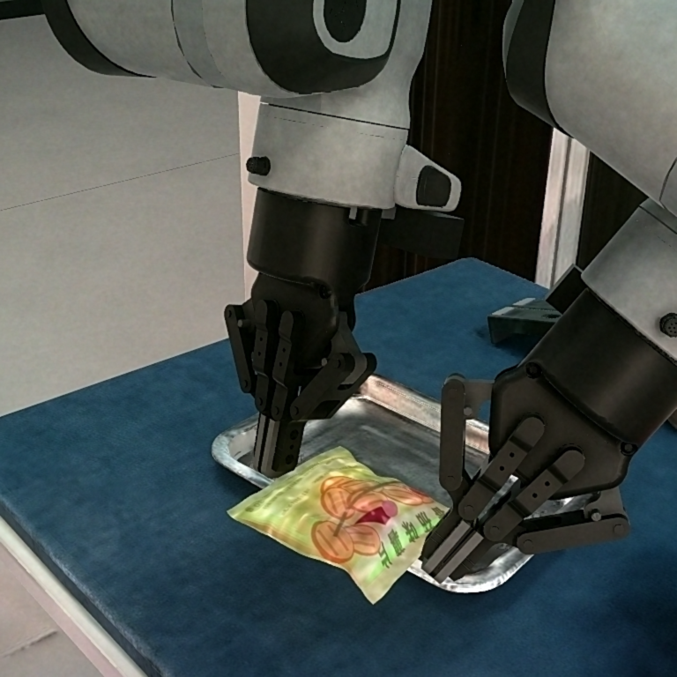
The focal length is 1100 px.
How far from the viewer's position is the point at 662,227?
1.728 ft

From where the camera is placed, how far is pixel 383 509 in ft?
2.062

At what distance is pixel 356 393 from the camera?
907mm

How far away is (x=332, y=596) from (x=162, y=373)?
319 millimetres

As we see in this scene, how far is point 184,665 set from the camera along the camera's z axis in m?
0.637

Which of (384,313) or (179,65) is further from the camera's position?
(384,313)

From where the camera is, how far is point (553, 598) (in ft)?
2.281

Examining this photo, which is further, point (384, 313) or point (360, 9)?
point (384, 313)

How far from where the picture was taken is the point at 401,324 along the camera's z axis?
1.034m

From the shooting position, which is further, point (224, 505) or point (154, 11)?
point (224, 505)

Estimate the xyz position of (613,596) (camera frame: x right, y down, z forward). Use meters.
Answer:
(0.175, 0.164, 0.698)

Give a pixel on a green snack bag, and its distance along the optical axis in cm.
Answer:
(360, 538), 61.4 cm

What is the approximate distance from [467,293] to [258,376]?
46.7 centimetres

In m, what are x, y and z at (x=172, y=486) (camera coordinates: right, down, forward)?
(-0.120, 0.107, 0.795)

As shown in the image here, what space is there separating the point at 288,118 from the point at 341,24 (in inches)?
3.37

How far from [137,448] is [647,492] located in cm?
38.2

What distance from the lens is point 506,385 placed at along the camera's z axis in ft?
1.875

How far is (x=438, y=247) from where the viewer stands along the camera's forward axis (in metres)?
0.657
